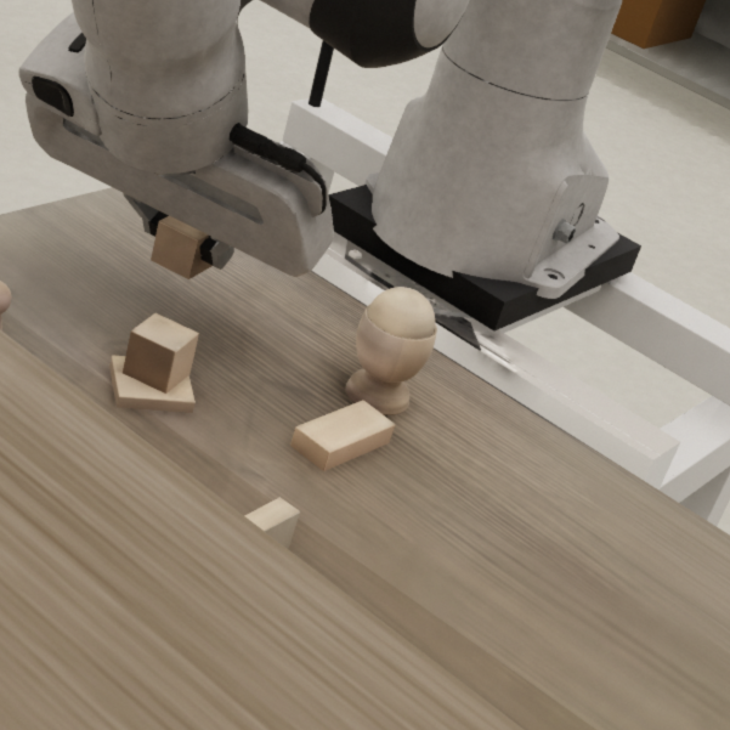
**Compare the flat square wooden block at (177,399) with the spot at (726,345): which one is closer to the camera?**
the flat square wooden block at (177,399)

**Give me the range from the camera to the wooden egg cup at (391,367). Report lengths in cm. No need to be exact.**
88 centimeters

**what is distance between the wooden cube at (151,340) and the flat square wooden block at (177,399)
Report lengths in cm. No need to be exact.**
4 centimeters

**How far is the spot at (726,345) away from the wooden egg cup at (391,367), in cm? No need to be exact.**
36 centimeters

